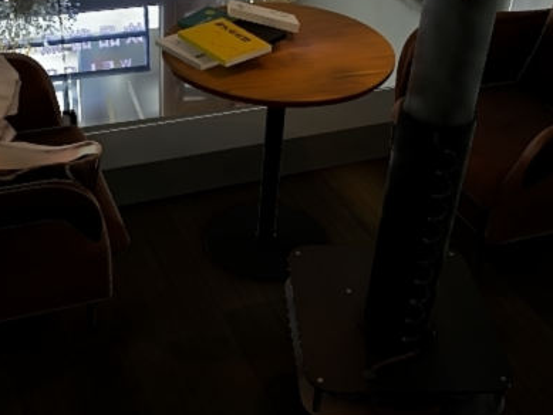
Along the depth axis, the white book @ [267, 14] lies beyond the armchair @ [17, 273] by 0.4 metres.
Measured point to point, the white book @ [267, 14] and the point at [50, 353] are 1.2 metres apart.
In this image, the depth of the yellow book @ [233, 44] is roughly 2.4 metres.
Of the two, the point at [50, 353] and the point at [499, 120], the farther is the point at [499, 120].
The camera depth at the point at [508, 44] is 3.1 metres.
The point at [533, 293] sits 2.8 metres from the camera.
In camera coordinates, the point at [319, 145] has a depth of 3.3 metres.
